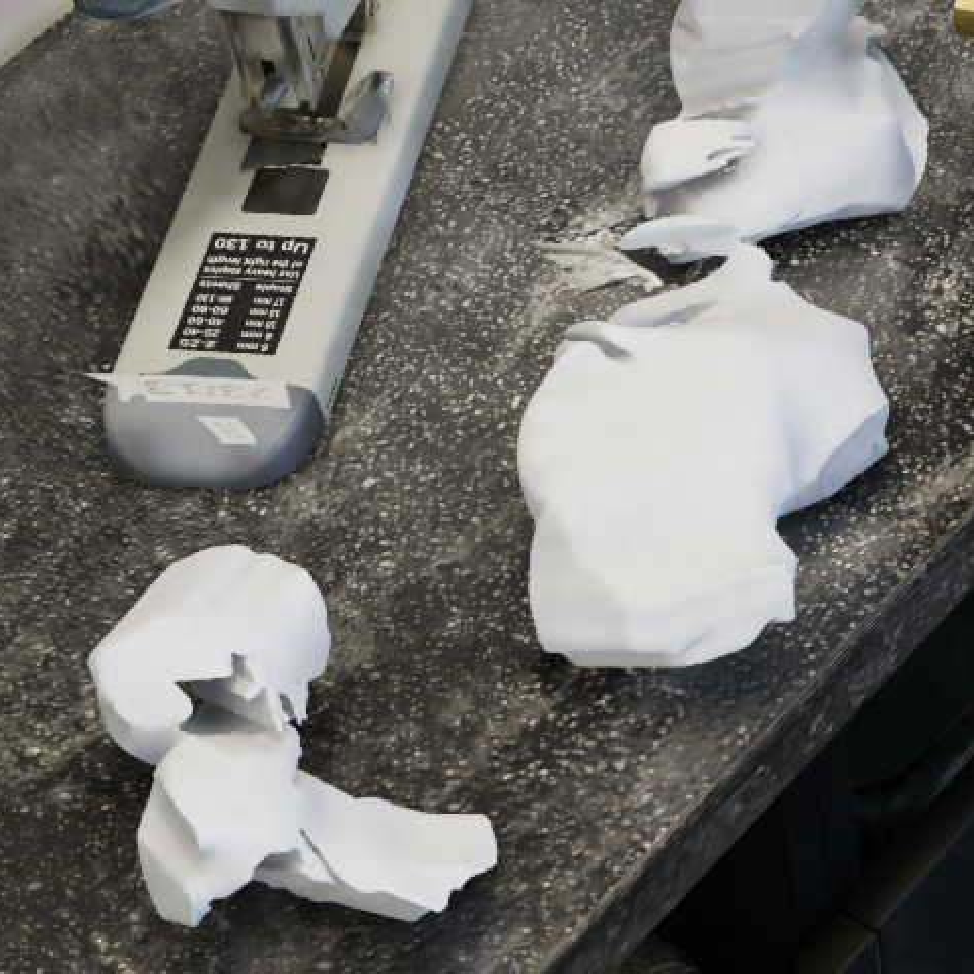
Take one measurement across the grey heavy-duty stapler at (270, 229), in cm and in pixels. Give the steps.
Actual size ≈ 8.4 cm
Edges: (180, 199), (379, 265)
Size in pixels = √((379 − 180)² + (265 − 199)²) = 210 px
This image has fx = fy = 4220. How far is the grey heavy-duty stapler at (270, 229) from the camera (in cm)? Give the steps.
Distance = focal length × actual size ÷ size in pixels = 4220 × 8.4 ÷ 210 = 168.8 cm
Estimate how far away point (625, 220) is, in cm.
162.3
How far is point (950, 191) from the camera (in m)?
1.616
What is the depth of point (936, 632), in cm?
212.3
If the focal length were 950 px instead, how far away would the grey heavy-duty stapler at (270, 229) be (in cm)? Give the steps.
Distance = focal length × actual size ÷ size in pixels = 950 × 8.4 ÷ 210 = 38.0 cm
